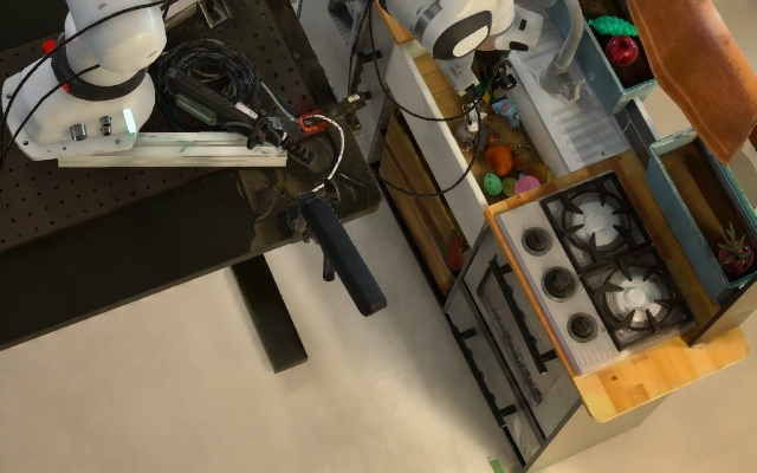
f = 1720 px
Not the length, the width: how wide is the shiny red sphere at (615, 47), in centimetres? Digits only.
5
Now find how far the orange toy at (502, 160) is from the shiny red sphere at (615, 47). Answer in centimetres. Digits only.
27
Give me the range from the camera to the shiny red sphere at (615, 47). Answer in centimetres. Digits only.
275
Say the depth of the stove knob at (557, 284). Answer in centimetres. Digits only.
272
